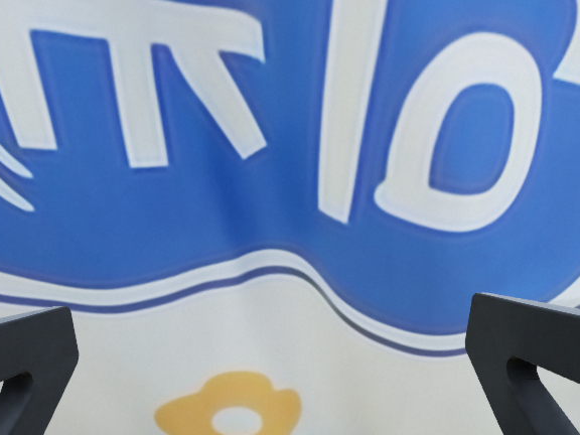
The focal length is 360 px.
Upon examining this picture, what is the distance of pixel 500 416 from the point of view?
70mm

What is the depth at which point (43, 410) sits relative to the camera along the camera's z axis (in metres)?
0.070

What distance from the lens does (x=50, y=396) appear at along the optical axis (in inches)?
2.84

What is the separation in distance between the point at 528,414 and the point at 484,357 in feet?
0.044

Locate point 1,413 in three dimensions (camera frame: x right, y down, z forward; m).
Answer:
(-0.052, 0.035, 0.064)

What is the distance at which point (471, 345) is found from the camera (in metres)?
0.081

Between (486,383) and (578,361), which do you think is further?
(486,383)

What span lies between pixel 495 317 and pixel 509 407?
1.6 cm

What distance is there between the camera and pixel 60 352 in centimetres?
7.6

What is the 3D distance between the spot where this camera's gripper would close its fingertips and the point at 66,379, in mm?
46

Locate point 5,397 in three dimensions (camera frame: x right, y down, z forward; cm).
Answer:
(-5.3, 3.3, 6.6)

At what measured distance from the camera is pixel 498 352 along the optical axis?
0.233 feet

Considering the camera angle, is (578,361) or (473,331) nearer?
(578,361)

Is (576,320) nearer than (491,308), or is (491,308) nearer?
(576,320)

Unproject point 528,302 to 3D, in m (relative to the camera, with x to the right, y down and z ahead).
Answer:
(0.042, 0.015, 0.065)

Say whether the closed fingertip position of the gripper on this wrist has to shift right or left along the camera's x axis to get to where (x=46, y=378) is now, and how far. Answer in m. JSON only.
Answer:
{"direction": "left", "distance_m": 0.044}

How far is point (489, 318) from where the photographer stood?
74 millimetres

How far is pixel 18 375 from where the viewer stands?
0.066m

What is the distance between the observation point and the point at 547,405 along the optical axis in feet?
0.211

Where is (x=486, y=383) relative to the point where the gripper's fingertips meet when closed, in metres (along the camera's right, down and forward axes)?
(0.044, 0.009, -0.007)

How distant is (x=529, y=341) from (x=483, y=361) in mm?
16

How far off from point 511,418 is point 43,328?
0.090 m

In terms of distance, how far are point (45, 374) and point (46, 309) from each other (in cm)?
1.2
